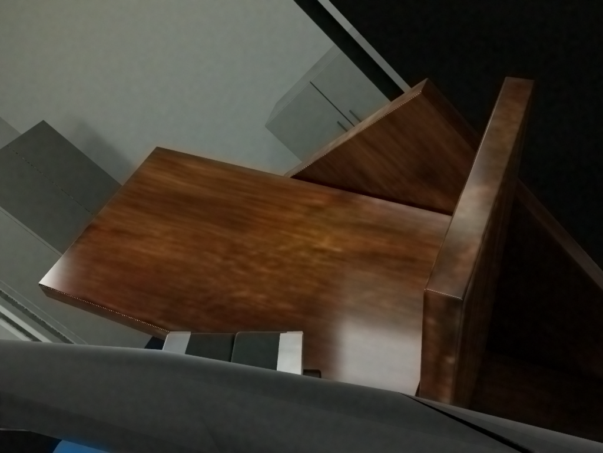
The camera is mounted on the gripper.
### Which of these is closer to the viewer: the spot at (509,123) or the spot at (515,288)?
the spot at (509,123)

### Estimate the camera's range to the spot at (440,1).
57.5 centimetres

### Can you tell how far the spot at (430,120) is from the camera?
34.0 centimetres

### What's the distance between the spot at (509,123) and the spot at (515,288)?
17.6 centimetres

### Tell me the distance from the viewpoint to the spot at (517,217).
36.4 centimetres

